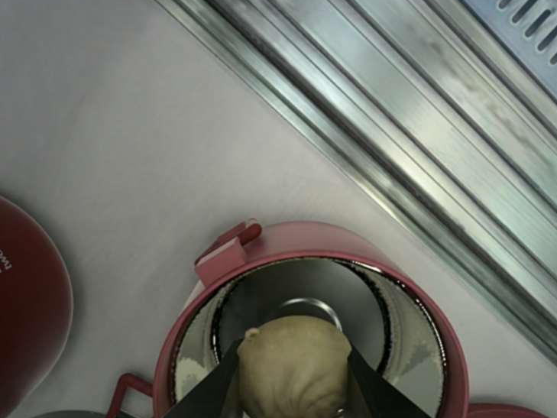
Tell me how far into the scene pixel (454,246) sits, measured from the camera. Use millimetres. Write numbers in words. Two hundred twenty-six millimetres.
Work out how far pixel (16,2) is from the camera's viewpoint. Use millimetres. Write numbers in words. One hundred ninety-three millimetres.
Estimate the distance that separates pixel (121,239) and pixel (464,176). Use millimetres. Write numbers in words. Two hundred twelve millimetres.
